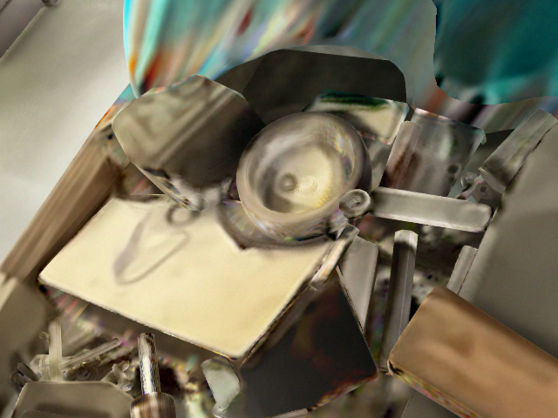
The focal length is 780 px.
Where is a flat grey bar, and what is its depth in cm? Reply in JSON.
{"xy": [455, 207], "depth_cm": 24.0}
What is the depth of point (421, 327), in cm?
19.4
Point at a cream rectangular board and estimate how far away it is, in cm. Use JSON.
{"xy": [243, 269], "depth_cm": 27.8}
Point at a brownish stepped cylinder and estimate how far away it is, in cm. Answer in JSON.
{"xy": [163, 402], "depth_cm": 25.7}
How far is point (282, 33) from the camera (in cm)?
27.9
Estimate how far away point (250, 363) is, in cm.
25.6
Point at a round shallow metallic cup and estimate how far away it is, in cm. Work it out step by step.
Location: (279, 192)
Edge pixels: (236, 183), (372, 169)
Apparent span = √((372 - 236)² + (183 - 169)²) = 137 px
Actual span ≈ 4.9 cm
Distance from the camera = focal length × actual span / apparent span = 780 × 4.9 / 137 = 27.9 cm
